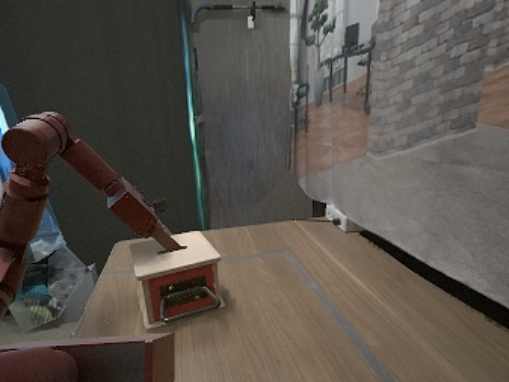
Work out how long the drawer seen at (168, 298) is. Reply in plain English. I'd guess 11.4 cm.
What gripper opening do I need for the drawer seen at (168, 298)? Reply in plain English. roughly 8.1 cm
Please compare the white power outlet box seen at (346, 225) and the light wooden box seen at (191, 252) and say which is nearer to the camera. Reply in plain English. The light wooden box is closest.
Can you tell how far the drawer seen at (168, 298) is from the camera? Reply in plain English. Roughly 55.7 cm from the viewpoint.
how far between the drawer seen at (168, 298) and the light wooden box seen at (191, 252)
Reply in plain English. It comes to 9.1 cm.
